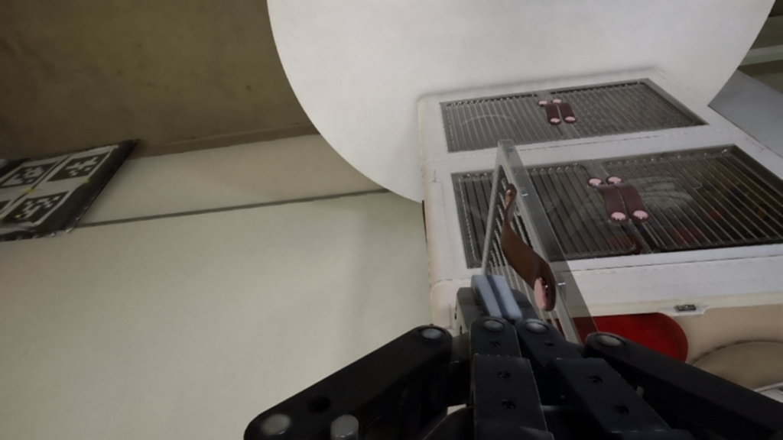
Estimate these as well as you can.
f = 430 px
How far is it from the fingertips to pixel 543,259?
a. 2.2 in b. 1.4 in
a
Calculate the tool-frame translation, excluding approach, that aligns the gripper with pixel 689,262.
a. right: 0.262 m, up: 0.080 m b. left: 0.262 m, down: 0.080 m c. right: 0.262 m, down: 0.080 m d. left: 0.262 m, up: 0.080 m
c
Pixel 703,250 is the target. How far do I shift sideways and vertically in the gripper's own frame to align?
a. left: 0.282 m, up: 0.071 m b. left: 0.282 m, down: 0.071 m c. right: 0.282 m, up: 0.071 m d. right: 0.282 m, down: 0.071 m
d
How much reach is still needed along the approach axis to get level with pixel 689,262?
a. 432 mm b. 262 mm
b
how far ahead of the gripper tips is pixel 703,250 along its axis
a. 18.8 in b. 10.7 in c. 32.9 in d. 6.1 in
b
